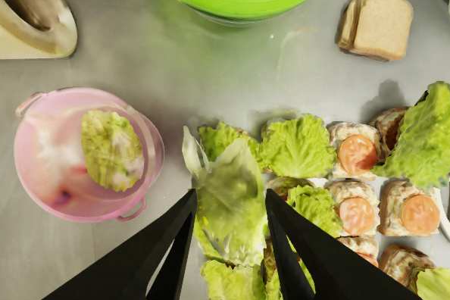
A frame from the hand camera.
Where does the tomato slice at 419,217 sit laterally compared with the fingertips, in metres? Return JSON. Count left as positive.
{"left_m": -0.301}
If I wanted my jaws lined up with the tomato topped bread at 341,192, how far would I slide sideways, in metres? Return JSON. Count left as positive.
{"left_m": -0.176}
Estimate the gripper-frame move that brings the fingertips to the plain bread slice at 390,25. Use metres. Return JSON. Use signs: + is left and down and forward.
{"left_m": -0.257, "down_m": -0.143, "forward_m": 0.213}
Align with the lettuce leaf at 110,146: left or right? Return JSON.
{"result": "left"}
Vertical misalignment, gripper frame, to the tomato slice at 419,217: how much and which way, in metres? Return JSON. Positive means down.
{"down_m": 0.132}
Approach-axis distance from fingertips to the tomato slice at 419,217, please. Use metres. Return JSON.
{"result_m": 0.073}
